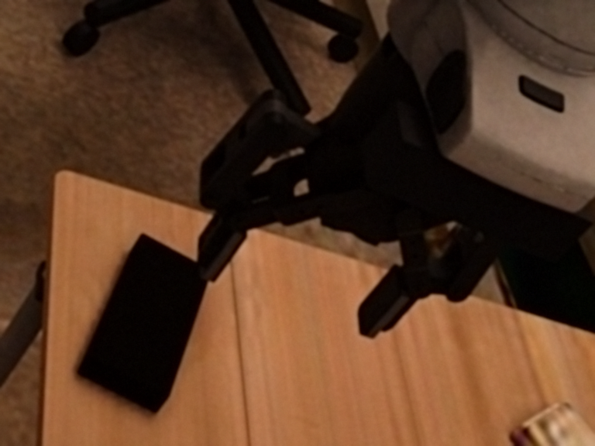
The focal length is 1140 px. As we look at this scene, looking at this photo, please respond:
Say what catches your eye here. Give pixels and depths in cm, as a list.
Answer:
- black rectangular block (175, 289): 83.3 cm

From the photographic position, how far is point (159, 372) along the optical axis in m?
0.771

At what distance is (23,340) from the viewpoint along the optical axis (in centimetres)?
91.0

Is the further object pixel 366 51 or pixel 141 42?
pixel 366 51

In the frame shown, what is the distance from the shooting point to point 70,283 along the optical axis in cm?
81.5

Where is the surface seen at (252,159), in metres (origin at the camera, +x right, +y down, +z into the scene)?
(-0.020, -0.028, 0.503)

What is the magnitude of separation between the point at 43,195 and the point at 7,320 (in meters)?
0.231

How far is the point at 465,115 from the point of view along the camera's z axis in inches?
16.06

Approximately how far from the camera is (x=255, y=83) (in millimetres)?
1984

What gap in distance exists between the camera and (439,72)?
0.432m

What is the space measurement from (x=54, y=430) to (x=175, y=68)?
1.230 meters

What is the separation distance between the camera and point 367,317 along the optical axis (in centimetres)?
58.9

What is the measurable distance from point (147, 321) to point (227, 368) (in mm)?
78

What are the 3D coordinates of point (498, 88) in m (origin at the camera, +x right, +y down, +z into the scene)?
(0.074, -0.049, 0.418)

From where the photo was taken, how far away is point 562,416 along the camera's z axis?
974 millimetres

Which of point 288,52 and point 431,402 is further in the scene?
point 288,52

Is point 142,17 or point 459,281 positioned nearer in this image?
point 459,281

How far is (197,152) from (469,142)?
4.519 ft
